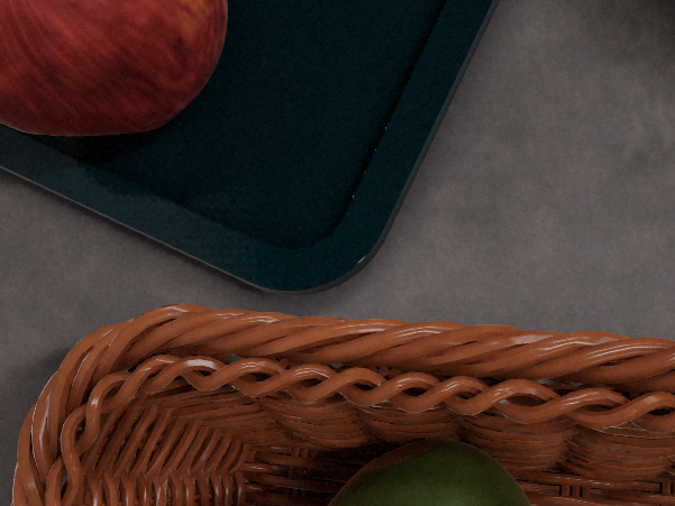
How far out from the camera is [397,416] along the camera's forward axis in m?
0.178

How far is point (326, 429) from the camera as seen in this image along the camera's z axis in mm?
196

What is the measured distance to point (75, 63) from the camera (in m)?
0.184

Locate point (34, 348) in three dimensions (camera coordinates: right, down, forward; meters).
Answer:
(-0.091, 0.029, 0.240)

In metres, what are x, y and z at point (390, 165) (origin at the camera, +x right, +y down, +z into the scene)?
(0.013, -0.023, 0.227)

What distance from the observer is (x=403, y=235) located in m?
0.231

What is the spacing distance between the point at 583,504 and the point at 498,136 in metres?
0.098

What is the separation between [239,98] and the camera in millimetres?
242

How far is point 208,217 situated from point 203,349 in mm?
72

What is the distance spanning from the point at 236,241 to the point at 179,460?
64mm

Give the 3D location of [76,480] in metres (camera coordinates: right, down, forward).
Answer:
(-0.055, 0.048, 0.165)

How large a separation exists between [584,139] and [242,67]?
9.6cm

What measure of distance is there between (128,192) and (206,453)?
0.080 metres

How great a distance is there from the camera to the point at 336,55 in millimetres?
240

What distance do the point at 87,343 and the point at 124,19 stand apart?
0.070 metres

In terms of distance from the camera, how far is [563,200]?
0.744 ft

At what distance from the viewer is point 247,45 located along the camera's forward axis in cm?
24.4

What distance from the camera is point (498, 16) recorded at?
238 mm
